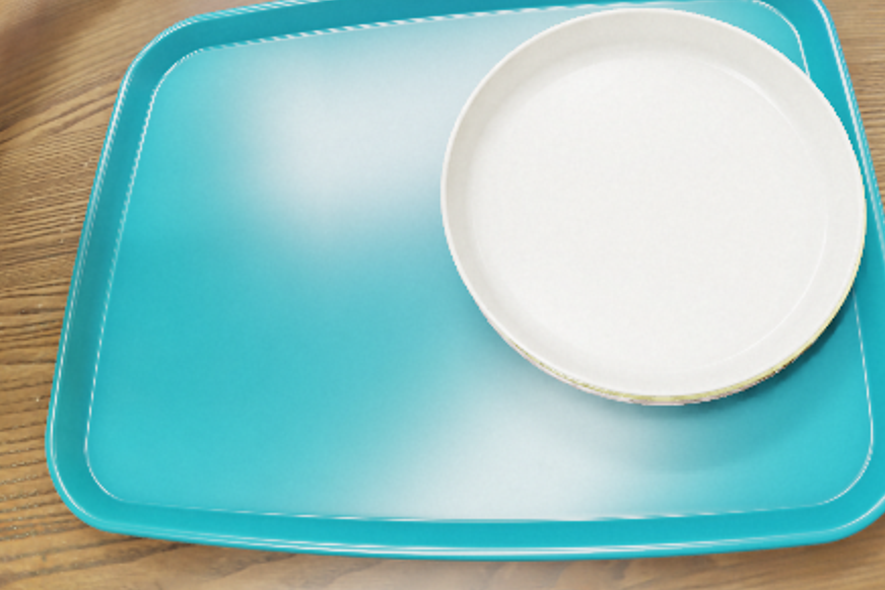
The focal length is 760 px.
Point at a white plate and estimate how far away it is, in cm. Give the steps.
Pixel: (611, 191)
Edge pixels: (440, 202), (862, 202)
Size in pixels = 862 − 440 = 422 px
Physical size ≈ 18.6 cm
Distance from the camera = focal length × physical size ÷ size in pixels = 760 × 18.6 ÷ 422 = 33.5 cm
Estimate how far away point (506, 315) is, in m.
0.315
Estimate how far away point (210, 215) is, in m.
0.387
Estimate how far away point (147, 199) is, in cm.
39.8
